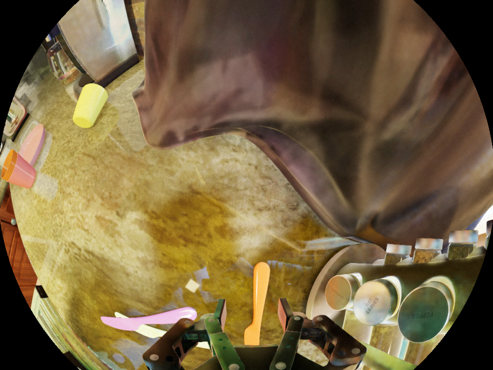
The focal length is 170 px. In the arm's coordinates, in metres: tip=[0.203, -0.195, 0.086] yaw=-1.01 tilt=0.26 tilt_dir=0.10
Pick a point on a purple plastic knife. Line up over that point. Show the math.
Purple plastic knife: at (170, 319)
Spot straight below the gripper: (246, 292)
Error right in the image ~ -0.106 m
Error up in the image ~ -0.046 m
Image right, in the arm's axes = (cos(yaw), sin(yaw)) = (cos(-1.01), sin(-1.01)) = (0.532, -0.847)
Image up, in the arm's axes = (-sin(yaw), cos(yaw)) = (0.847, 0.532)
Move = error right * image right + error up * image up = -0.106 * (0.532, -0.847) + (-0.046) * (0.847, 0.532) = (-0.095, 0.065) m
Goal = tip + move = (0.203, -0.195) + (-0.095, 0.065) = (0.108, -0.130) m
Distance to move = sqrt((-0.095)**2 + 0.065**2) = 0.115 m
Lined up already (within 0.02 m)? 0.115 >= 0.02, so no
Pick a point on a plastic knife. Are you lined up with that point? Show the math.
Plastic knife: at (251, 332)
Spot straight below the gripper: (246, 292)
Error right in the image ~ 0.007 m
Error up in the image ~ -0.066 m
Image right, in the arm's axes = (cos(yaw), sin(yaw)) = (cos(-1.01), sin(-1.01)) = (0.532, -0.847)
Image up, in the arm's axes = (-sin(yaw), cos(yaw)) = (0.847, 0.532)
Move = error right * image right + error up * image up = 0.007 * (0.532, -0.847) + (-0.066) * (0.847, 0.532) = (-0.052, -0.041) m
Goal = tip + move = (0.203, -0.195) + (-0.052, -0.041) = (0.151, -0.236) m
Distance to move = sqrt((-0.052)**2 + (-0.041)**2) = 0.066 m
Lined up (within 0.02 m)? 0.066 >= 0.02, so no
